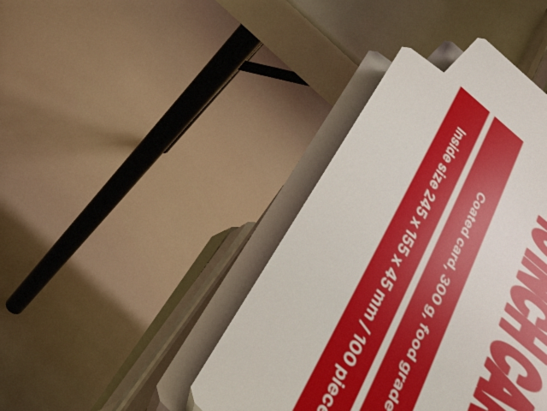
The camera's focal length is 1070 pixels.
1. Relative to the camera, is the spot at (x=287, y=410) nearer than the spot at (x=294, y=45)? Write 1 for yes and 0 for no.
1
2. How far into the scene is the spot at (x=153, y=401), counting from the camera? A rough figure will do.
Roughly 0.39 m from the viewpoint.
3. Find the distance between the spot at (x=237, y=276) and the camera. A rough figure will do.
About 0.43 m.
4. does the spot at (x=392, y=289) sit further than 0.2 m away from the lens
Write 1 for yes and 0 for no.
1
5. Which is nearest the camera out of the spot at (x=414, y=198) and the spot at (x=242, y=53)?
It looks like the spot at (x=414, y=198) is nearer.
